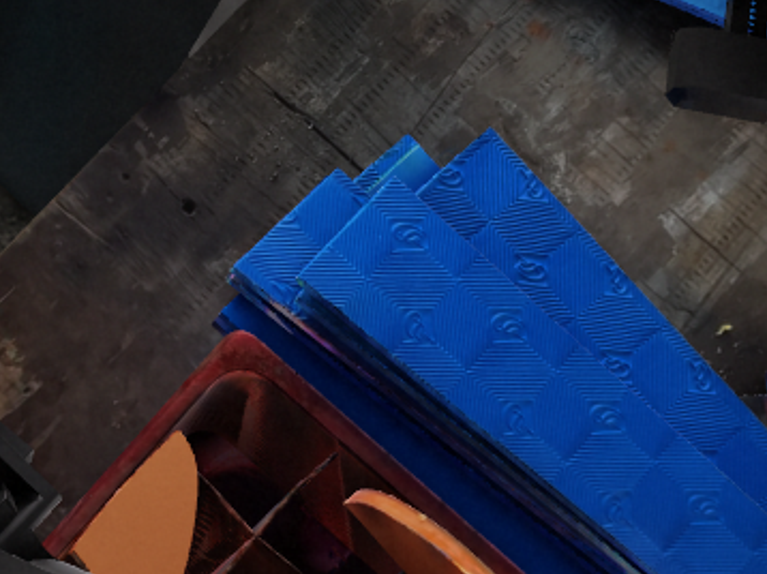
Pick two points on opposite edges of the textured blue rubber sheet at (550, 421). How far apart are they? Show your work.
Actual size ≈ 7.5 cm
Edge pixels: (505, 472), (603, 364)
Size in the image = √((603 − 505)² + (472 − 364)²) = 146 px
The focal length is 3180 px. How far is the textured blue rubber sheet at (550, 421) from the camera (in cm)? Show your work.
Depth = focal length × actual size ÷ size in the image = 3180 × 7.5 ÷ 146 = 163.4 cm
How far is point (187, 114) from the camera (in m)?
1.78
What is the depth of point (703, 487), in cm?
162.1
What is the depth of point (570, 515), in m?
1.61
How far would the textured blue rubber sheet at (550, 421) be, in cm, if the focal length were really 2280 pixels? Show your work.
Depth = focal length × actual size ÷ size in the image = 2280 × 7.5 ÷ 146 = 117.1 cm
